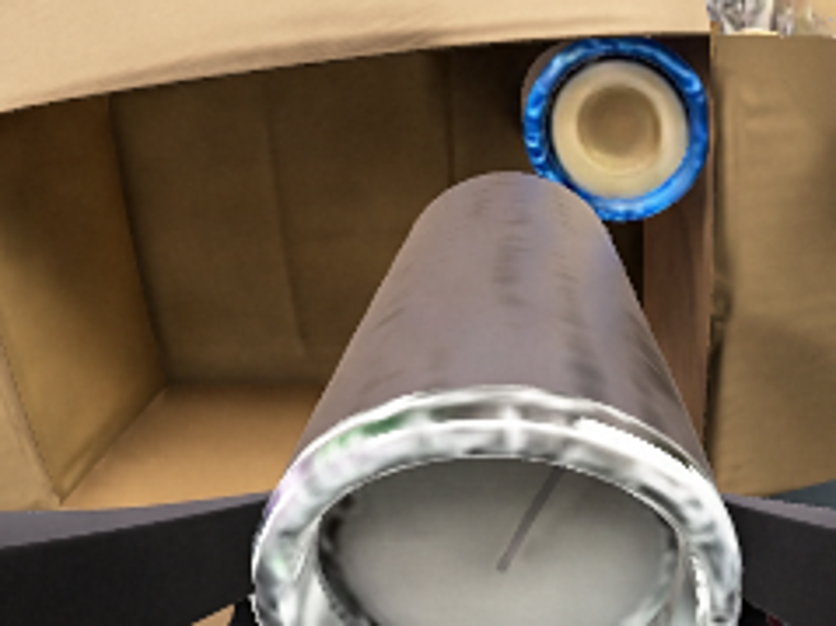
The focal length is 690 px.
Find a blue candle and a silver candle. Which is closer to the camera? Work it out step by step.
Blue candle: at (575, 113), depth ~ 18.4 cm
Silver candle: at (508, 526), depth ~ 6.9 cm
Depths: 6.9 < 18.4
Answer: silver candle
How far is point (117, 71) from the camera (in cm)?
17.2
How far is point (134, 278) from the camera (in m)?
0.303
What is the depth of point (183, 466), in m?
0.254
